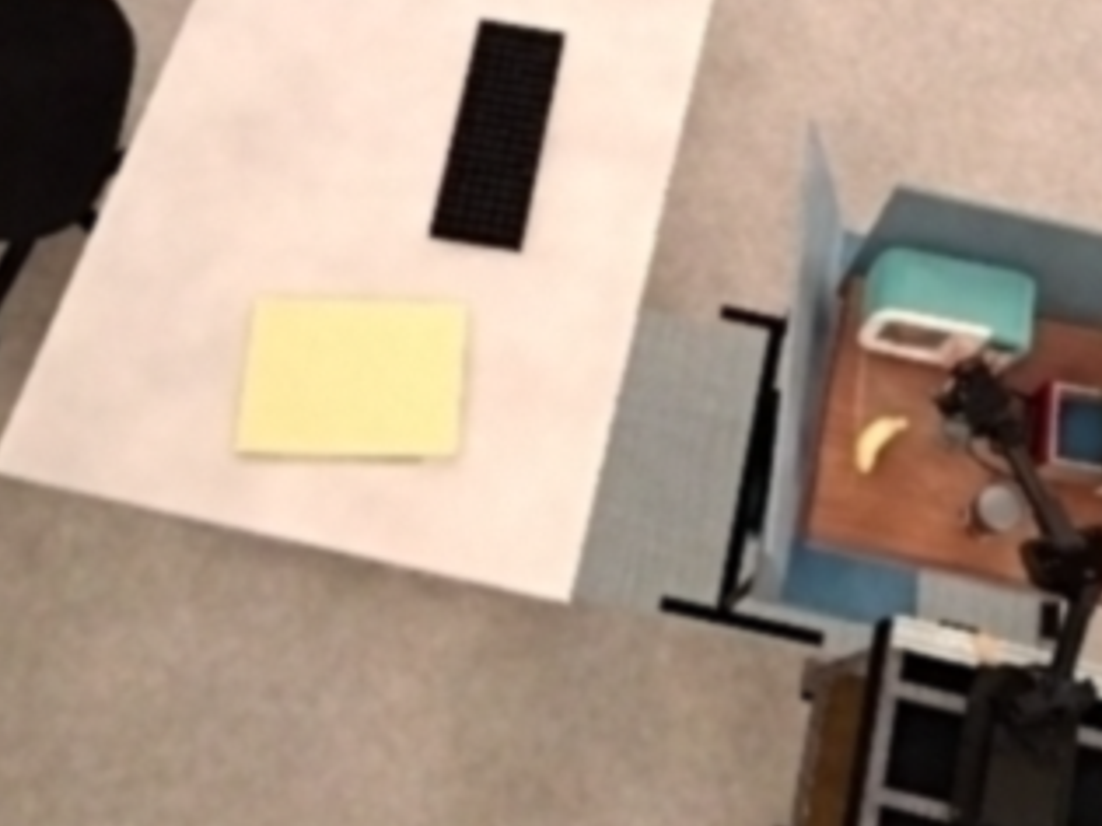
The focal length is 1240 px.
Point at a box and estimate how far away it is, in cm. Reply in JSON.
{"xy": [1033, 428], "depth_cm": 171.5}
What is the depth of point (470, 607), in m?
2.238
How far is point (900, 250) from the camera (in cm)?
169.3
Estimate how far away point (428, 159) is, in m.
1.778
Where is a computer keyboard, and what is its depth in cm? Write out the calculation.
Location: (509, 162)
Edge pixels: (455, 126), (541, 144)
Apparent size = √((541 - 455)² + (144 - 126)²) = 88 px
Real size ≈ 12.7 cm
Distance = focal length · real size / apparent size = 1240 · 12.7 / 88 = 179.0 cm
